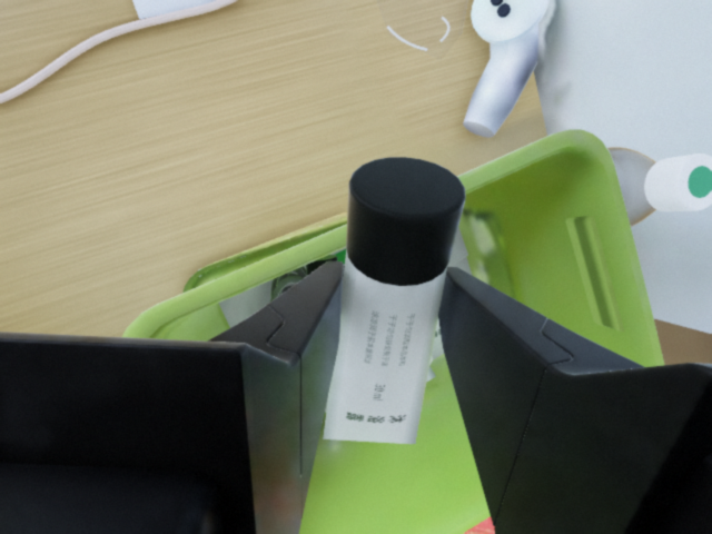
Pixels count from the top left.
Of the pink charging cable at 81,47 and the white handheld gadget at 500,96, the one nearer the lens is the pink charging cable.
The range from the camera to the point at 224,296 is 183 millimetres.
From the lens, the point at 506,277 is about 339 millimetres away.
